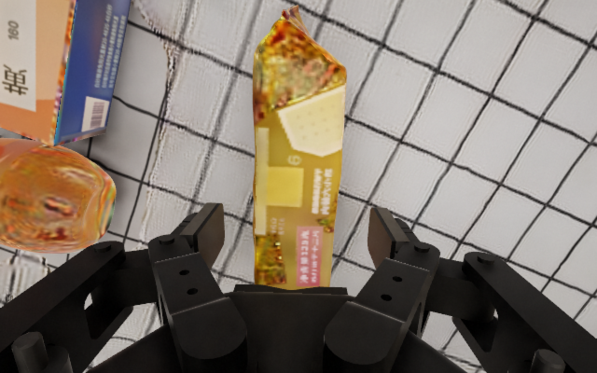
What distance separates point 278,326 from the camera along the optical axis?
2.88 inches

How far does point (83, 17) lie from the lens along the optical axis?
0.154m

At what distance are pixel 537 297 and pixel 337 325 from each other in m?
0.059

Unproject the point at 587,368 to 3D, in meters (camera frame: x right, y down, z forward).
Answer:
(0.056, 0.036, 0.063)

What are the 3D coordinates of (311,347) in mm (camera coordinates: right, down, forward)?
(3, 34, 68)

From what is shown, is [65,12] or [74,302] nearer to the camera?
[74,302]

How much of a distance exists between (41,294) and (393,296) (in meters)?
0.087

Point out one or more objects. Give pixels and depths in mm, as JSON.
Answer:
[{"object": "yellow gold biscuit pack", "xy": [304, 102], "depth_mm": 154}]

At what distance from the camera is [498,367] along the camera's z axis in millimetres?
85

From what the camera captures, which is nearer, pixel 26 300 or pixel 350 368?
pixel 350 368

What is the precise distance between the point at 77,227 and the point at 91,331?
4.18 inches

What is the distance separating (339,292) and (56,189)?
0.545 feet

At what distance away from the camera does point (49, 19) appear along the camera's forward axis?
0.489 feet

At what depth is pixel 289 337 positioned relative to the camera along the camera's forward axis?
70mm

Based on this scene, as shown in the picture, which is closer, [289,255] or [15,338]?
[15,338]

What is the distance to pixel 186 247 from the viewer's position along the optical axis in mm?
105

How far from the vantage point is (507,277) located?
9.3cm

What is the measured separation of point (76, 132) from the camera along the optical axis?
7.10 inches
